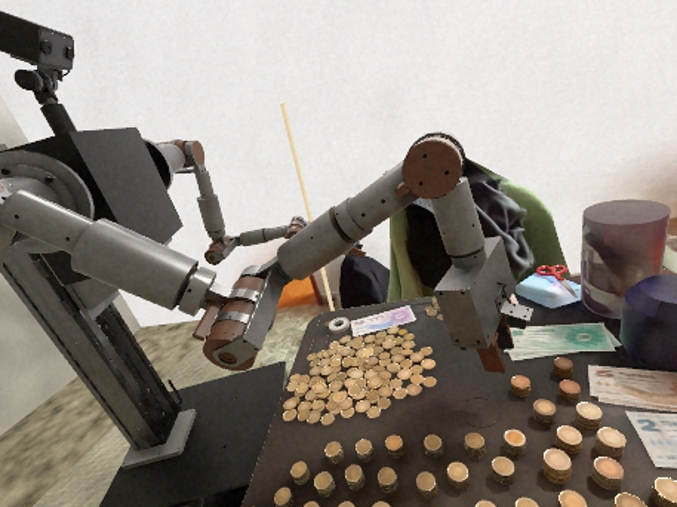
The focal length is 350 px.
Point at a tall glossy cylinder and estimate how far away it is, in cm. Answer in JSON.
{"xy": [618, 233], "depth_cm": 56.1}
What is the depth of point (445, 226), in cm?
41.6
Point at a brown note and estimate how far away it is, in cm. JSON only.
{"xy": [627, 384], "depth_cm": 50.8}
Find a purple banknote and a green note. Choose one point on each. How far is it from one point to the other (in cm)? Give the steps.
Purple banknote: pixel (385, 320), depth ≈ 80.8 cm
Green note: pixel (585, 334), depth ≈ 61.3 cm
Offset across the image ≈ 33.0 cm
Depth offset = 80.8 − 61.3 = 19.5 cm
Straight-line distance = √(offset across the image² + depth offset²) = √(33.0² + 19.5²) = 38.3 cm
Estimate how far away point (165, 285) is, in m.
0.42
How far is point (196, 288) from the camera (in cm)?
43.4
